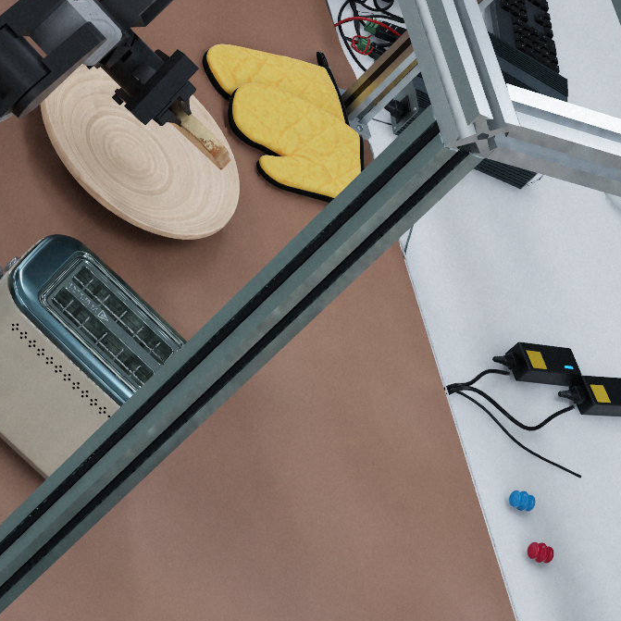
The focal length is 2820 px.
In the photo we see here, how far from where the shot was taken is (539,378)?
12.829 ft

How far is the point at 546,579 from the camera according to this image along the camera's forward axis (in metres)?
3.68

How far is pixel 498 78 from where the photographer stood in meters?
2.00

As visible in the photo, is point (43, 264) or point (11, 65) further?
point (43, 264)

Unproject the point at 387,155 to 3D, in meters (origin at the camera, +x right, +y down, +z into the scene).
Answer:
(0.055, -0.112, 2.033)

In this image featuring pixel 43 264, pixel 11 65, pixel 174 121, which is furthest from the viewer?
pixel 174 121

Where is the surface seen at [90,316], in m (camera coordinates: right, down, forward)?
(-0.245, 0.007, 3.142)

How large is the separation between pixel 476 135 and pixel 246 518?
1452 millimetres

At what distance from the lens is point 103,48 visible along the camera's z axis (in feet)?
10.34

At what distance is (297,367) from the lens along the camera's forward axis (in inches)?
141.68

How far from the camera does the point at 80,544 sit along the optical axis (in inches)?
124.98

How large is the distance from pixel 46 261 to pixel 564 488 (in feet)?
3.21

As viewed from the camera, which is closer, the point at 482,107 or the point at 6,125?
the point at 482,107

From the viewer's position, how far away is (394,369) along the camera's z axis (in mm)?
3722

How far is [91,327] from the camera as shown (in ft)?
10.36

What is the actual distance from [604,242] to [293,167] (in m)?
0.64

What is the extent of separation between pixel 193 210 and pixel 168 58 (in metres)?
0.40
